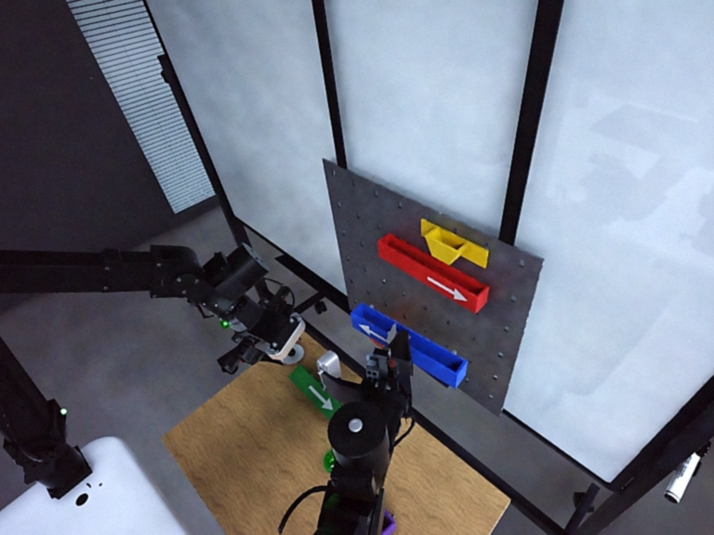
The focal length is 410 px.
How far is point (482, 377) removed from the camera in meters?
0.69

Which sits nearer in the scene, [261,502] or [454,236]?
[454,236]

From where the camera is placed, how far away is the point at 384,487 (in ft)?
2.23

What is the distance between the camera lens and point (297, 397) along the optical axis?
81.7 cm

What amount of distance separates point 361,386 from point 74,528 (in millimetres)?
530

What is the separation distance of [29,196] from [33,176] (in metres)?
0.10

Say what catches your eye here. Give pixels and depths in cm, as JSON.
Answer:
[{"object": "pegboard", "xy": [393, 220], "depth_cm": 63.7}, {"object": "blue chute", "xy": [456, 371], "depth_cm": 53.8}, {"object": "yellow hopper", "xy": [440, 247], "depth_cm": 54.2}, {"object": "red chute", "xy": [401, 250], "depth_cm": 65.5}]

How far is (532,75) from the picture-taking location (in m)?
0.36

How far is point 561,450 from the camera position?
71.0 centimetres

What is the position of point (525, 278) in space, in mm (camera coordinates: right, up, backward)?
(211, -13, -497)

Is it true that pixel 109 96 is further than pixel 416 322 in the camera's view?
Yes

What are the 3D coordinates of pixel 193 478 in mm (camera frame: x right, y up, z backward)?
(-283, -368, -728)

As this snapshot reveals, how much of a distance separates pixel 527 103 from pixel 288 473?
2.208 ft

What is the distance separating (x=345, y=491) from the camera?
1.455 ft

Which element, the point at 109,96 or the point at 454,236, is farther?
the point at 109,96

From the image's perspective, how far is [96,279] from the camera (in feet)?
1.76

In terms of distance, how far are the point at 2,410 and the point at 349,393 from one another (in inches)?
17.93

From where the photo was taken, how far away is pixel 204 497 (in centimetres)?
70.4
